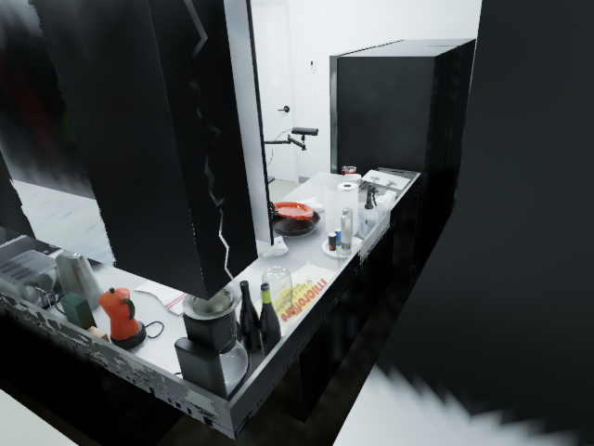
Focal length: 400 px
Query: Report the depth value at the wine bottle at (266, 323).
Result: 1.40 meters
Query: Report the depth value at the silver pepper mill at (345, 241).
Result: 2.01 meters
Query: Report the depth value at the white board at (401, 184).
Result: 2.71 meters
Query: Report the depth value at point (328, 330).
Result: 2.18 meters
Query: Report the depth value at the green coffee package at (76, 317).
Result: 1.54 meters
Query: Report the depth value at the red moka pot at (119, 321).
Result: 1.51 meters
Query: Find the depth of point (341, 142).
Result: 3.07 meters
Query: Is the separation between point (403, 287) and the camera under 2 meters?
Result: No
